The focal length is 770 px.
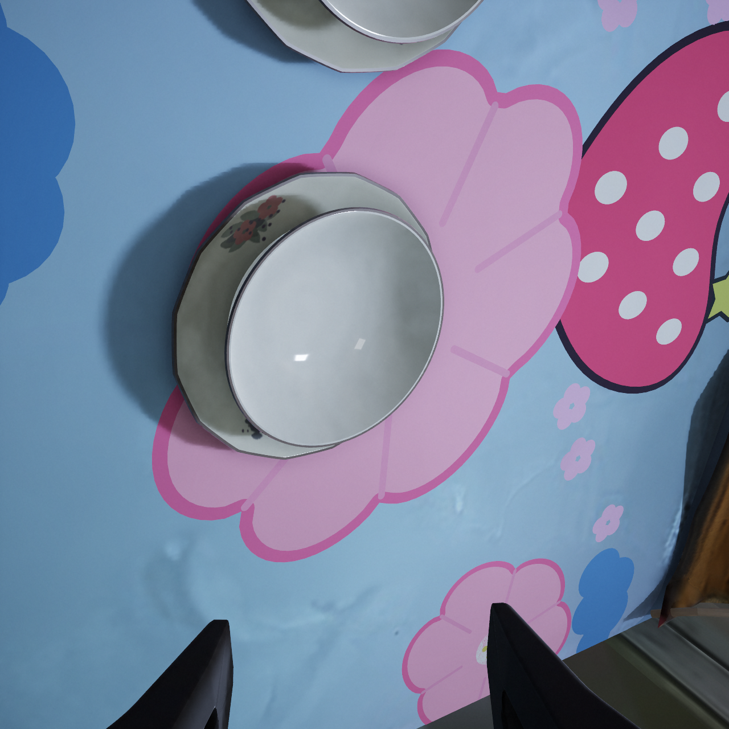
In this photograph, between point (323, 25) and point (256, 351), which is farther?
point (256, 351)

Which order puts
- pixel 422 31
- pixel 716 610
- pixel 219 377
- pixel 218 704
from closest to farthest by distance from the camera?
1. pixel 218 704
2. pixel 422 31
3. pixel 219 377
4. pixel 716 610

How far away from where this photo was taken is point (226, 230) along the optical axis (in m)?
0.260

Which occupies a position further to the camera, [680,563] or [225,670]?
[680,563]

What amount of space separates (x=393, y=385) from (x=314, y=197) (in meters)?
0.079

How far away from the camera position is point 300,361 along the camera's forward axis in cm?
30.3

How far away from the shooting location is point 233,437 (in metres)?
0.294

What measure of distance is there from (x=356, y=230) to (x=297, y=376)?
62 mm

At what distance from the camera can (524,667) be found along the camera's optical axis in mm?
111

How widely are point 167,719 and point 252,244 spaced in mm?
201

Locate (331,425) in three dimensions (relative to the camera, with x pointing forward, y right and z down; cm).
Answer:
(29.7, -1.3, 2.3)

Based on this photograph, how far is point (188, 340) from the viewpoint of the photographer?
0.272 metres

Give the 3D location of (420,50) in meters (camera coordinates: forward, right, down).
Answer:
(0.273, 0.020, -0.111)

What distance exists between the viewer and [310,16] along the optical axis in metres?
0.256

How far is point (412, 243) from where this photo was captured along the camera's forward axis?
11.06 inches

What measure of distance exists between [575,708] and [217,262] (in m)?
0.206

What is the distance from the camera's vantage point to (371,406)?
304 millimetres
